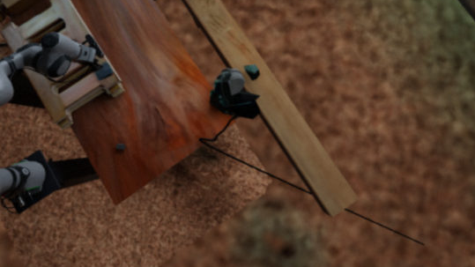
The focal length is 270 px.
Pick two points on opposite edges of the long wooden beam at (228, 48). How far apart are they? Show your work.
Actual size ~ 19.9 cm
Opposite edges: (218, 55), (246, 36)
Size in pixels = sqrt((246 - 218)**2 + (55 - 36)**2) = 34 px
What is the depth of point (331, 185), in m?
1.40
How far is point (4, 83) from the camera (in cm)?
92.8
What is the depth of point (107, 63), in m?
1.43
